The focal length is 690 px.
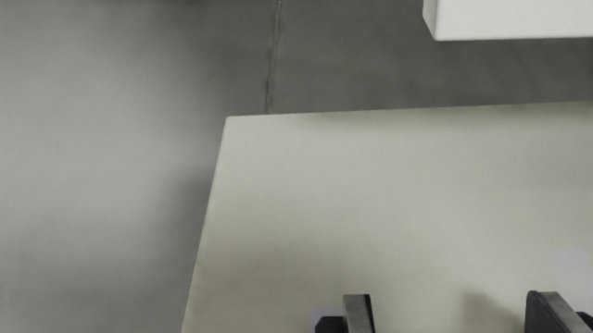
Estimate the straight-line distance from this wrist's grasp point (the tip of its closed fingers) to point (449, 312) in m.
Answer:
0.019

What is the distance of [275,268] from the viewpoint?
20.3 centimetres

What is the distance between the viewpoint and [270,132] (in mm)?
274

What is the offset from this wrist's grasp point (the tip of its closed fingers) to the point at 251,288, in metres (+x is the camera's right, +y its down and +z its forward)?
(-0.049, -0.004, 0.030)

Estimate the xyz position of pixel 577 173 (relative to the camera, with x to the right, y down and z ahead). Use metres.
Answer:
(0.097, 0.002, 0.238)

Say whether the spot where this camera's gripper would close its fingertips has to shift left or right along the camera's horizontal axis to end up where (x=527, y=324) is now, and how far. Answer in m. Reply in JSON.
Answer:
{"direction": "right", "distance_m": 0.019}

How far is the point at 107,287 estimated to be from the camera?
0.370 meters

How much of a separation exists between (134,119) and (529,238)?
15.16 inches

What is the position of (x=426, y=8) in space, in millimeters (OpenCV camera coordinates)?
(34, -41, 178)

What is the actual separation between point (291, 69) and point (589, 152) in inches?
14.97

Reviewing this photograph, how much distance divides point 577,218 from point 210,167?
0.960 ft

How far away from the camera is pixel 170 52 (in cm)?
64.9

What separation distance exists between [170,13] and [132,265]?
1.389 feet

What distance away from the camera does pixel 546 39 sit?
0.633m

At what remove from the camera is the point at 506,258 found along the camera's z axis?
0.662 ft

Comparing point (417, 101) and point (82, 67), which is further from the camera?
point (82, 67)

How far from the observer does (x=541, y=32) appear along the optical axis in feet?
0.556

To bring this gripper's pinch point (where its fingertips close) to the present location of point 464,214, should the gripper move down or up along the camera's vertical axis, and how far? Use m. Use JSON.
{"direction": "up", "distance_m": 0.024}

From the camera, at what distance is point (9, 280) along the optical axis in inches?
14.91

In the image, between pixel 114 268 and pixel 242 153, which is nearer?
pixel 242 153

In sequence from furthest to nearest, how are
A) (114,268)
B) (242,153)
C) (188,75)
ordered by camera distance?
(188,75) > (114,268) > (242,153)

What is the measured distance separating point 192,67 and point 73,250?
0.847 ft

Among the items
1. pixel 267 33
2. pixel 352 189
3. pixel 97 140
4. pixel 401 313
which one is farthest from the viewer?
pixel 267 33

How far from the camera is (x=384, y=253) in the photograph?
20.7cm

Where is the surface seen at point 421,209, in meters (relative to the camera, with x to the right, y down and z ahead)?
(0.041, 0.014, 0.225)

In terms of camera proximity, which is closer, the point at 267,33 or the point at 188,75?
the point at 188,75

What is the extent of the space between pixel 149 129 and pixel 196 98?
5.7cm
